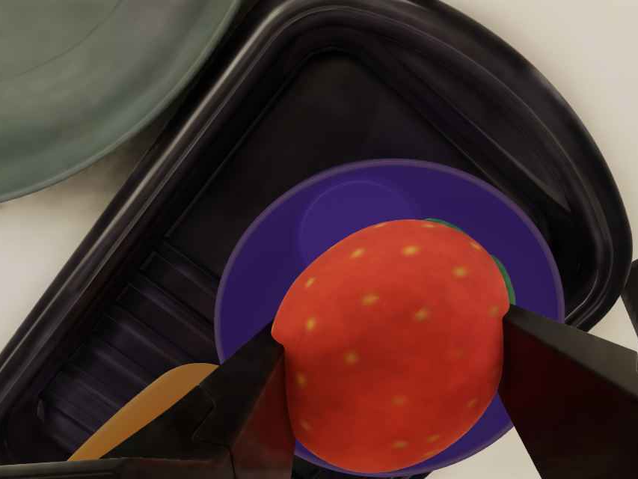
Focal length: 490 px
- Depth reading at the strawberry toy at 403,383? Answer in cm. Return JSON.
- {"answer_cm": 8.2}
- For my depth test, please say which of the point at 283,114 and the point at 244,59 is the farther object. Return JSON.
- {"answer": "point at 283,114"}
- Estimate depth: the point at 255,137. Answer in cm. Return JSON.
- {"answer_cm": 17.9}
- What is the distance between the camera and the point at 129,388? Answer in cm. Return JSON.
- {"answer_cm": 20.7}
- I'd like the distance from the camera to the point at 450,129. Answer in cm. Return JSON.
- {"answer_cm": 17.7}
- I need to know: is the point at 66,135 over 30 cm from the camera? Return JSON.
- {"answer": false}
